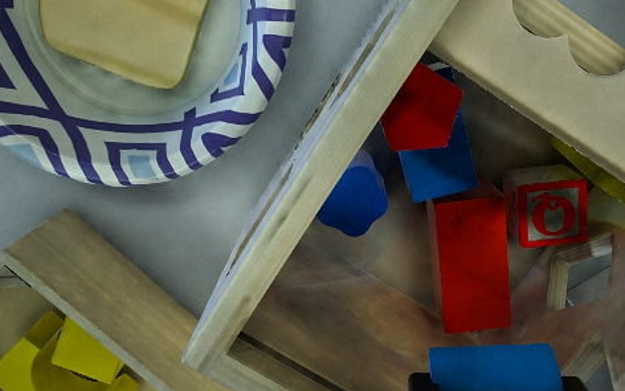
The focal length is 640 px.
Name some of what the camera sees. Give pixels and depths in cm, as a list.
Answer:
- yellow block (28, 375): 30.8 cm
- letter cube (555, 208): 27.1 cm
- wooden toy toast slice (126, 15): 28.6 cm
- long red block (458, 271): 27.7 cm

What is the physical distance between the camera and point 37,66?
0.297 meters

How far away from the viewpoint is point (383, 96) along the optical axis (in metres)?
0.160

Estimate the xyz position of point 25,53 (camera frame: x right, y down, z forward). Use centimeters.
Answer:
(-12.9, -6.4, 29.5)

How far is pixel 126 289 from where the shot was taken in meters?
0.306

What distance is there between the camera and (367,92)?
6.30 inches

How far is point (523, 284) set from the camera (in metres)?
0.307

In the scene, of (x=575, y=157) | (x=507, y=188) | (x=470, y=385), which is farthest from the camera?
(x=507, y=188)

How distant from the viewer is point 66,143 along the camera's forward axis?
0.281 meters

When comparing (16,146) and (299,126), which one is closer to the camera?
(16,146)

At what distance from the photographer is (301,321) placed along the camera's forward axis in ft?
0.743

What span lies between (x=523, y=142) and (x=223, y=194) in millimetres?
146

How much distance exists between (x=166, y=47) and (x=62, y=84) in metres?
0.053

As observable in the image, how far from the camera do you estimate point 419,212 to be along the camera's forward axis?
0.306 metres

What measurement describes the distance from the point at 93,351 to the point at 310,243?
11.4cm

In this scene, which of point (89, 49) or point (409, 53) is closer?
point (409, 53)

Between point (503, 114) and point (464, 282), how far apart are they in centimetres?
8.0

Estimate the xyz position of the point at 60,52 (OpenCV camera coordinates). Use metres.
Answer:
(-0.112, -0.064, 0.291)
